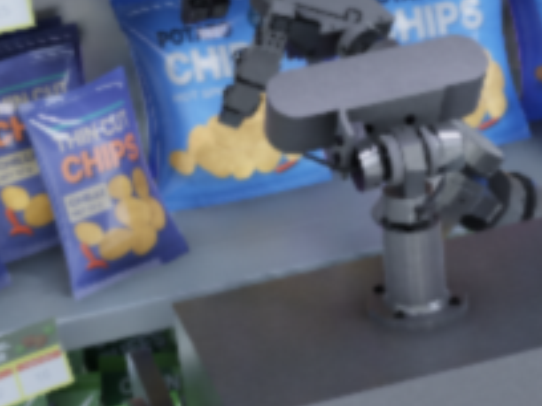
Input: Give me the range from the camera to the dark blue chip packet @ (89, 195). Roughly is fine.
Output: Its depth is about 144 cm.
Input: Give me the range from the camera to point (413, 200). Roughly is fine.
Output: Its depth is about 98 cm.
Input: Give me the range from the camera to point (253, 364). Roughly is fine.
Output: Its depth is about 99 cm.
Input: Give me the range from the camera to point (500, 91). Roughly is fine.
Output: Its depth is about 166 cm.
Input: Give me the range from the camera to point (426, 203). Roughly is fine.
Output: Its depth is about 99 cm.
Input: Give me the range from the camera to point (514, 388). Roughly is fine.
Output: Its depth is about 97 cm.
